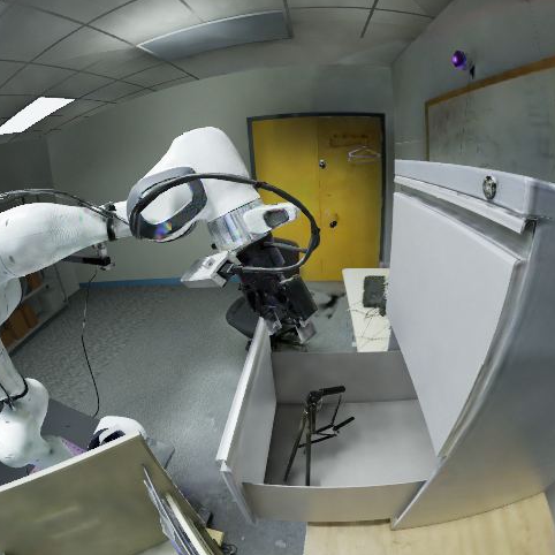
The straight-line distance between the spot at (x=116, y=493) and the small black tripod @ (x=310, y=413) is 36.3 cm.
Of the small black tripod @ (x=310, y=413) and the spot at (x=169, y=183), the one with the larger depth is the small black tripod @ (x=310, y=413).
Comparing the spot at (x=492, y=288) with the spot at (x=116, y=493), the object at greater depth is the spot at (x=116, y=493).
